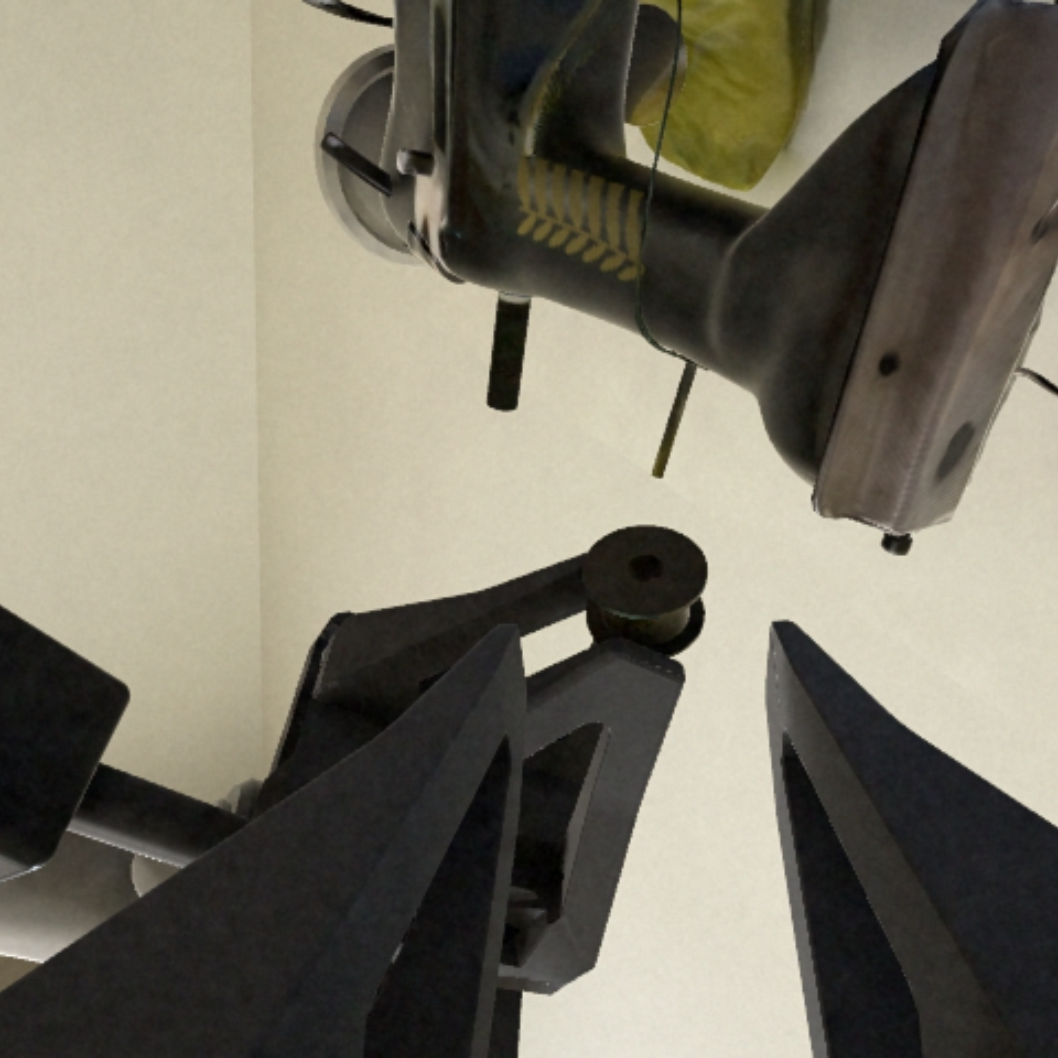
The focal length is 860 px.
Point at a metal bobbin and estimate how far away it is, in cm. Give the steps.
Position in the image: (651, 591)
Edge pixels: (586, 590), (702, 590)
Apparent size = 702 - 586 = 116 px
Actual size ~ 1.8 cm
Depth = focal length * actual size / apparent size = 860 * 1.8 / 116 = 13.3 cm
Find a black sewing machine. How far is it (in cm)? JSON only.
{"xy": [895, 274], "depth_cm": 20.8}
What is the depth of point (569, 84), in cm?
34.4
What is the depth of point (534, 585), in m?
0.157
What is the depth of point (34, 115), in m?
1.309
